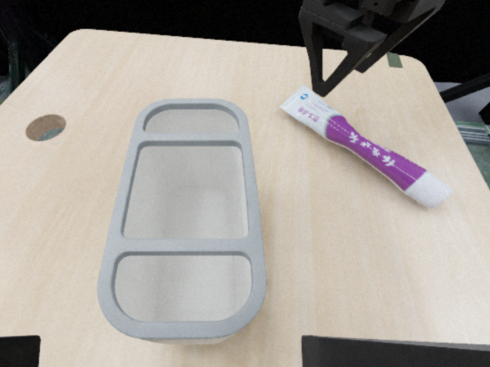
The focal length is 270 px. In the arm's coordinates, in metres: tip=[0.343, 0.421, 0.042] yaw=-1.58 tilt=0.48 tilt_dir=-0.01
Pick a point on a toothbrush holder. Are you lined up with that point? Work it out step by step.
Toothbrush holder: at (182, 237)
Where the gripper would land: (192, 362)
Gap right in the image: about -0.013 m
Gap up in the image: about 0.098 m
Image right, in the arm's axes = (cos(yaw), sin(yaw)) = (cos(-1.58), sin(-1.58)) = (-0.009, -1.000)
Image up, in the arm's axes = (-sin(yaw), cos(yaw)) = (1.000, -0.009)
Move = gap right * image right + gap up * image up = -0.013 * (-0.009, -1.000) + 0.098 * (1.000, -0.009) = (0.098, 0.012) m
New position = tip + move = (0.343, 0.421) + (0.098, 0.012) = (0.441, 0.433) m
Distance to move = sqrt(0.098^2 + 0.012^2) = 0.099 m
Lined up (within 0.02 m)? 0.099 >= 0.02, so no
